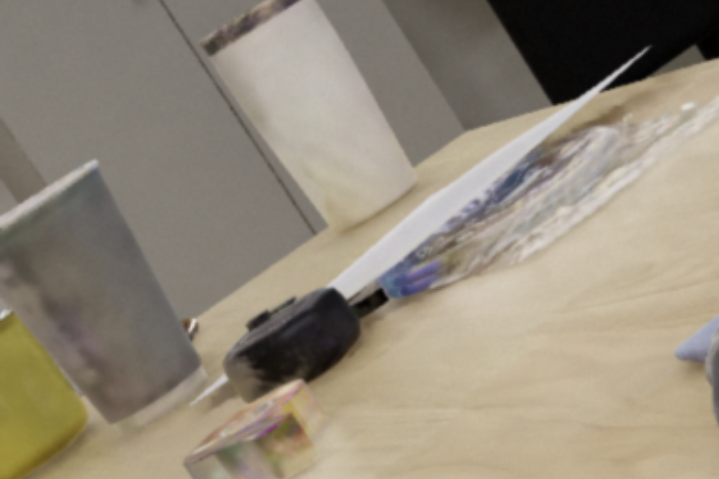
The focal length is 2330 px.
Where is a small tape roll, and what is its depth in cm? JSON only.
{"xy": [265, 447], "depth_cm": 94.9}
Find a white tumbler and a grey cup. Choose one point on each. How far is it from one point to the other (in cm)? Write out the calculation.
White tumbler: pixel (282, 61), depth: about 152.2 cm
Grey cup: pixel (44, 272), depth: about 126.4 cm
Difference in the image plane: about 16.9 cm
Depth difference = 152.2 - 126.4 = 25.8 cm
Total distance = sqrt(difference in the image plane^2 + depth difference^2) = sqrt(16.9^2 + 25.8^2) = 30.8 cm
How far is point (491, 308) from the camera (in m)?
1.032
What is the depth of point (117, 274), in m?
1.279
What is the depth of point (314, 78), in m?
1.529
